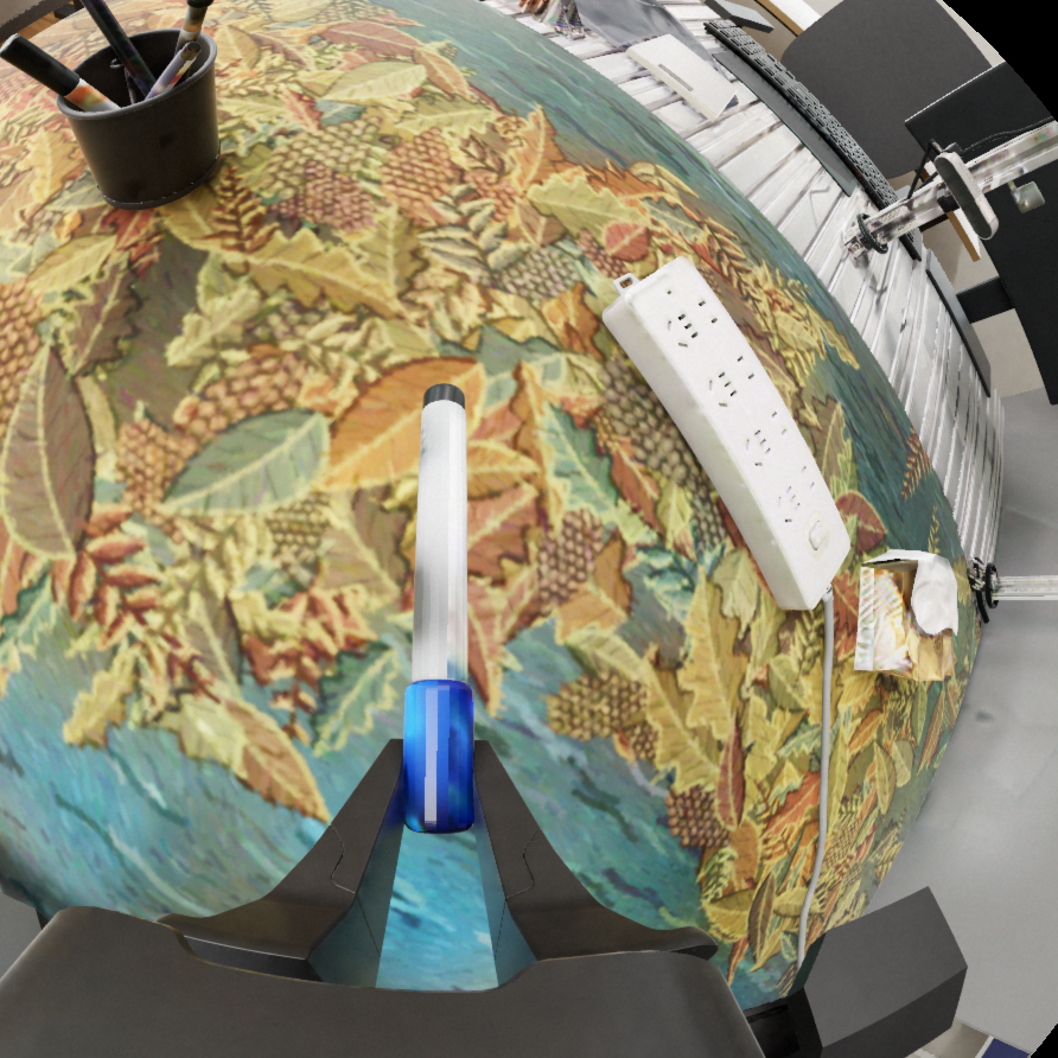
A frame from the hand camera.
Judging by the image, how wide do you think the white marker at (x=444, y=656) is (centimeters)?
1.4 cm

The white marker at (x=444, y=656) from the white power strip at (x=663, y=327), distance?
Options: 23.6 cm | 105.8 cm | 49.9 cm
23.6 cm

